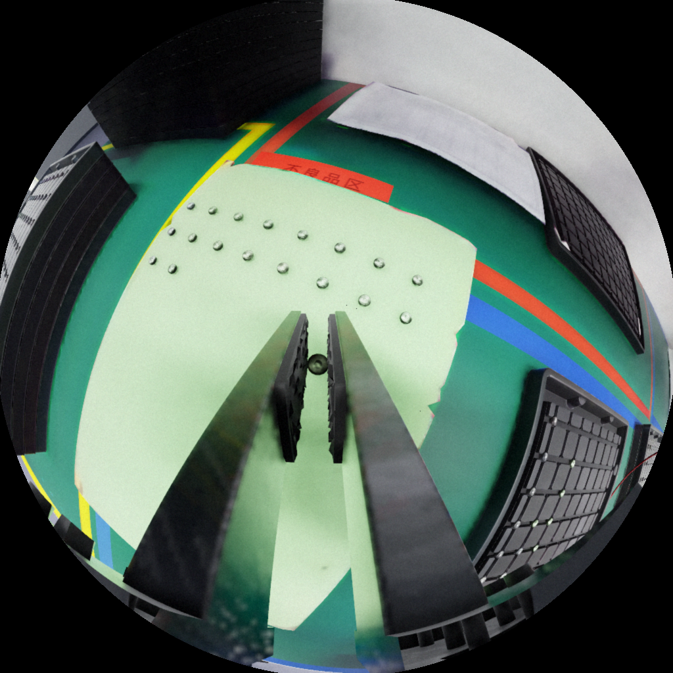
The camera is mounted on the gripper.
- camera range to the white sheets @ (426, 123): 19.9 centimeters
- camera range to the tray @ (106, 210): 14.5 centimeters
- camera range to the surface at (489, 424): 14.8 centimeters
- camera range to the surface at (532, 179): 19.6 centimeters
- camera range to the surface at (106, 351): 14.1 centimeters
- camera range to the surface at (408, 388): 14.9 centimeters
